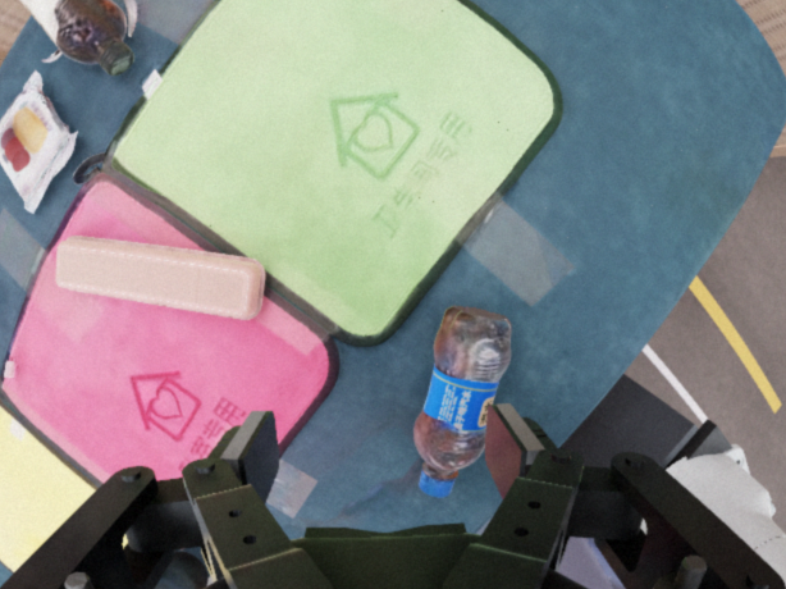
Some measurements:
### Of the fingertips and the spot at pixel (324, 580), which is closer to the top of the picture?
the fingertips

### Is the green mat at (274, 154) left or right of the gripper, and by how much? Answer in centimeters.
left: 8.3 centimeters

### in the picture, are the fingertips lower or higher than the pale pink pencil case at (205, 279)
lower

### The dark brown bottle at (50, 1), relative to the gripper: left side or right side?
left

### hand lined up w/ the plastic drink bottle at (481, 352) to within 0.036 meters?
no

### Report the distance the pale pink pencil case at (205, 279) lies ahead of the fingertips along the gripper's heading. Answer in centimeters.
20.5 centimeters

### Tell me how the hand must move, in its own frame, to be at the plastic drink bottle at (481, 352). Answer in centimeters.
right: 7.4 centimeters, down: 1.7 centimeters, forward: 17.3 centimeters

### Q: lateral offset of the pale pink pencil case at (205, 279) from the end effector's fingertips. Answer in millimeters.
left: 134 millimeters

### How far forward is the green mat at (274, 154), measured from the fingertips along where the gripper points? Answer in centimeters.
23.1 centimeters

